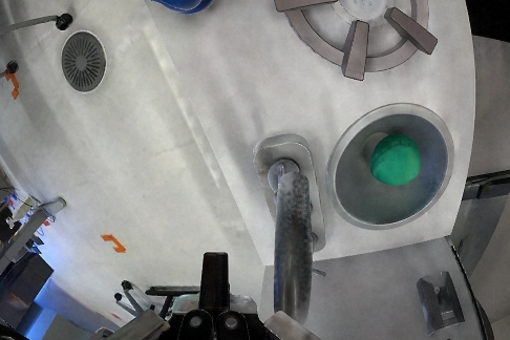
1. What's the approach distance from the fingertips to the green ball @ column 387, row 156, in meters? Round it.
0.11
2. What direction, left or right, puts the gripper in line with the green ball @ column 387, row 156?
right
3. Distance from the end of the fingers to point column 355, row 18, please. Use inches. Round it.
8
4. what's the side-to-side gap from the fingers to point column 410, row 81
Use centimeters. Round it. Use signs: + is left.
-17
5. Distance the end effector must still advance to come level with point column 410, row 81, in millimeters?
88
